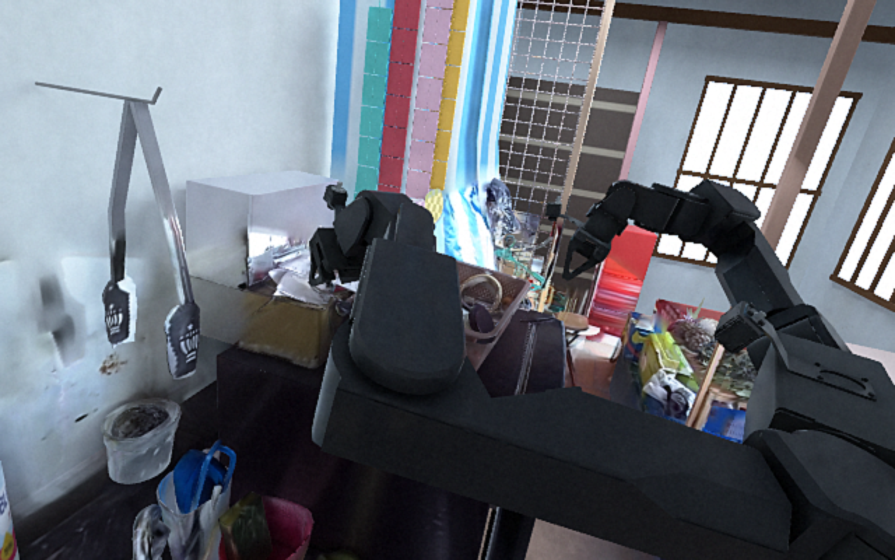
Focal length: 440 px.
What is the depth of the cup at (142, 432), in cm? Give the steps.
Actual size ≈ 11.4 cm
Edge pixels: (137, 400), (151, 477)
Size in the image = √((151 - 137)² + (477 - 400)²) = 78 px
Distance = focal length × actual size / size in the image = 440 × 11.4 / 78 = 64.3 cm
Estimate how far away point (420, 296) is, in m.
0.342
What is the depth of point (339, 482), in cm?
67.7
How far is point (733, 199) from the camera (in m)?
0.835
